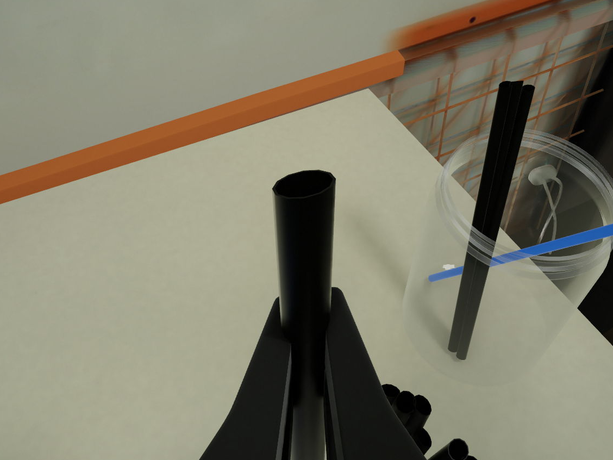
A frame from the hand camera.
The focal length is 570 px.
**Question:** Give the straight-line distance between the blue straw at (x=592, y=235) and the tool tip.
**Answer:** Around 29.6 cm.

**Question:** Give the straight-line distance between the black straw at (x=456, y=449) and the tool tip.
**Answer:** Around 16.3 cm.

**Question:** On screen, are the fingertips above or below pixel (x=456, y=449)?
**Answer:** Above.

